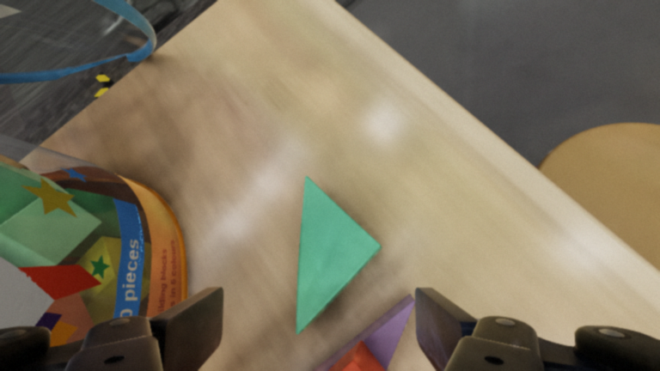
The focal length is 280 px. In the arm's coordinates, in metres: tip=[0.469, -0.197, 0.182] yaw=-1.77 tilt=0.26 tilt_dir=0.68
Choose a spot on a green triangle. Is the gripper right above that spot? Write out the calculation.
Green triangle: at (345, 246)
Going straight down, the gripper lands at: (350, 287)
Offset right in the image ≈ 0.002 m
Offset up in the image ≈ 0.029 m
Image right, in the arm's axes = (cos(yaw), sin(yaw)) = (cos(-1.77), sin(-1.77)) = (-0.198, -0.980)
Image up, in the arm's axes = (-sin(yaw), cos(yaw)) = (0.980, -0.198)
Move = offset right × image right + offset up × image up = 0.002 × (-0.198, -0.980) + 0.029 × (0.980, -0.198) = (0.028, -0.008) m
New position = tip + move = (0.469, -0.197) + (0.028, -0.008) = (0.497, -0.205) m
Distance to move = √(0.028² + (-0.008)²) = 0.029 m
Lined up (within 0.02 m)? 0.029 ≥ 0.02, so no
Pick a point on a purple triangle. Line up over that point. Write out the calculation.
Purple triangle: at (385, 329)
Going straight down, the gripper lands at: (350, 287)
Offset right in the image ≈ 0.025 m
Offset up in the image ≈ -0.019 m
Image right, in the arm's axes = (cos(yaw), sin(yaw)) = (cos(-1.77), sin(-1.77)) = (-0.198, -0.980)
Image up, in the arm's axes = (-sin(yaw), cos(yaw)) = (0.980, -0.198)
Move = offset right × image right + offset up × image up = 0.025 × (-0.198, -0.980) + (-0.019) × (0.980, -0.198) = (-0.024, -0.021) m
New position = tip + move = (0.469, -0.197) + (-0.024, -0.021) = (0.445, -0.218) m
Distance to move = √((-0.024)² + (-0.021)²) = 0.032 m
Lined up already (within 0.02 m)? 0.032 ≥ 0.02, so no
